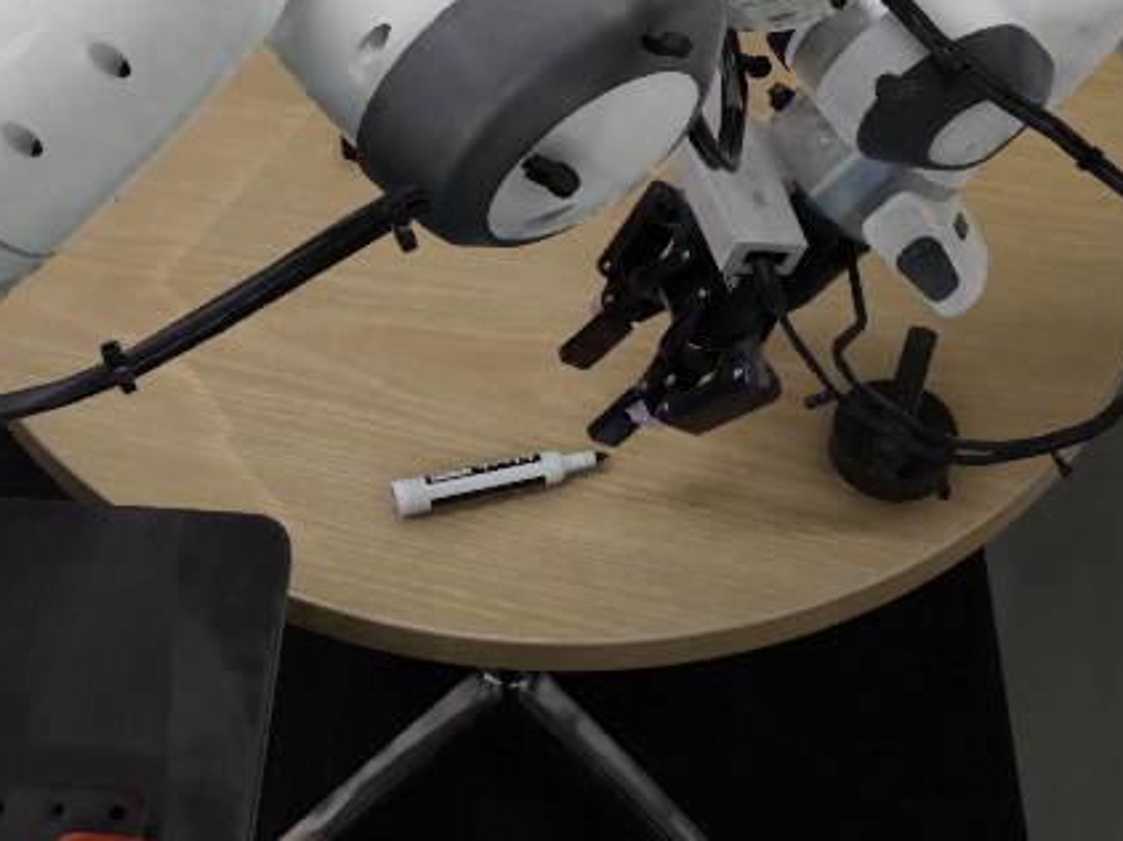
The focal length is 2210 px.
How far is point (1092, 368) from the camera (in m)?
1.262
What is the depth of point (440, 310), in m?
1.275
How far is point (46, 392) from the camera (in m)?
0.557
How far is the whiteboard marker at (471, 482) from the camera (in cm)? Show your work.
Physical size ≈ 12.2 cm
Edge pixels: (391, 500), (609, 452)
Size in pixels = √((609 − 391)² + (500 − 452)²) = 223 px
Distance from the camera = focal length × physical size / size in pixels = 2210 × 12.2 / 223 = 120.9 cm
